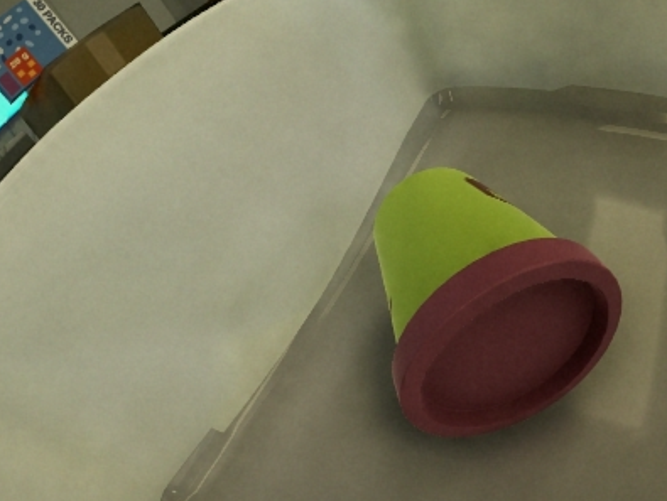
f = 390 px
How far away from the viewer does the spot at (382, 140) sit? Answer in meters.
0.16 m
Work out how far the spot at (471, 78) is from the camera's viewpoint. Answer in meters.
0.18 m
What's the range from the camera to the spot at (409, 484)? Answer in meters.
0.08 m
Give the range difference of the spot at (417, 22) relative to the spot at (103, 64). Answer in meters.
-0.73 m
